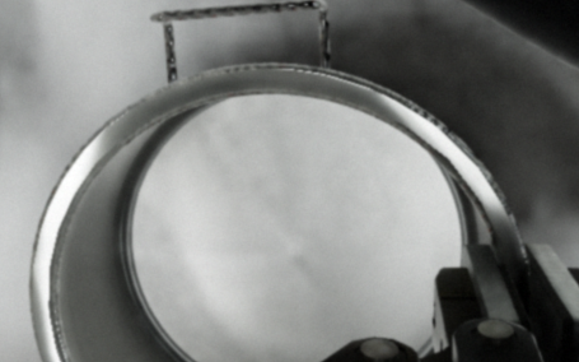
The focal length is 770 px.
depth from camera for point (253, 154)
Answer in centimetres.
roughly 18.1 centimetres
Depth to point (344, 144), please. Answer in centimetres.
roughly 17.8 centimetres
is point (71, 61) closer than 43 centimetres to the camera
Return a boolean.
true
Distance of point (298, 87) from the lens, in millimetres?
roughly 139 millimetres
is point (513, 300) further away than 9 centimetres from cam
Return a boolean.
true
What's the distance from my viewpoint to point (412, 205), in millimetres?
roughly 180 millimetres
